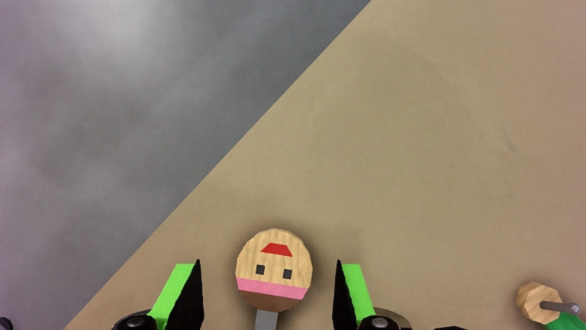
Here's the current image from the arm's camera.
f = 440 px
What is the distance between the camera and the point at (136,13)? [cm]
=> Looks like 113.6cm.
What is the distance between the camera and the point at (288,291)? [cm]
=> Looks like 20.7cm.
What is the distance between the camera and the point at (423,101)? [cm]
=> Looks like 21.9cm.
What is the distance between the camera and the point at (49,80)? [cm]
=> Looks like 113.0cm.
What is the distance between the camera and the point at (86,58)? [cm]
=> Looks like 113.2cm.
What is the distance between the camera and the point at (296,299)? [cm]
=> Looks like 20.7cm.
